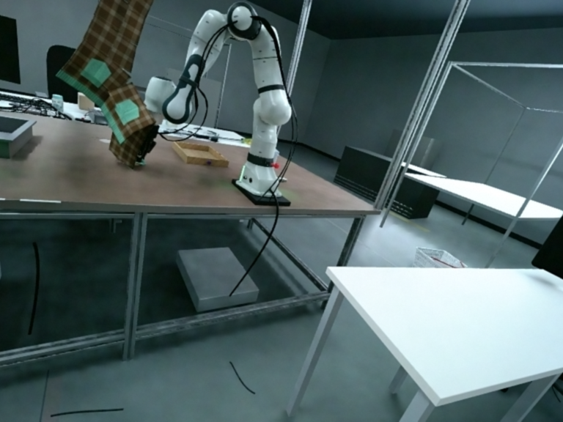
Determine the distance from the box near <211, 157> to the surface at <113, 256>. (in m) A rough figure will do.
roughly 0.9 m
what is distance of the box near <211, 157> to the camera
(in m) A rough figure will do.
roughly 1.7 m
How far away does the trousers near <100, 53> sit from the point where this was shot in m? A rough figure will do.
roughly 0.9 m
